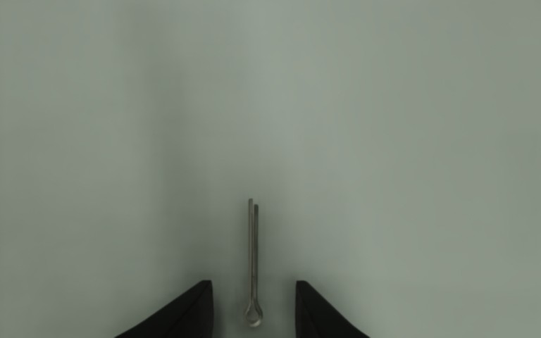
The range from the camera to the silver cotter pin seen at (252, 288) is 10.3cm.
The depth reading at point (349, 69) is 11.8cm.
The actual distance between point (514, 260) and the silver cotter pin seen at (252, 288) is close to 8.6cm.
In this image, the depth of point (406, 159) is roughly 11.2cm.
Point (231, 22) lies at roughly 12.1cm from the camera.
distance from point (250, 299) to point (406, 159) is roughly 7.0cm
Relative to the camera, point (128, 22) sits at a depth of 12.1cm.
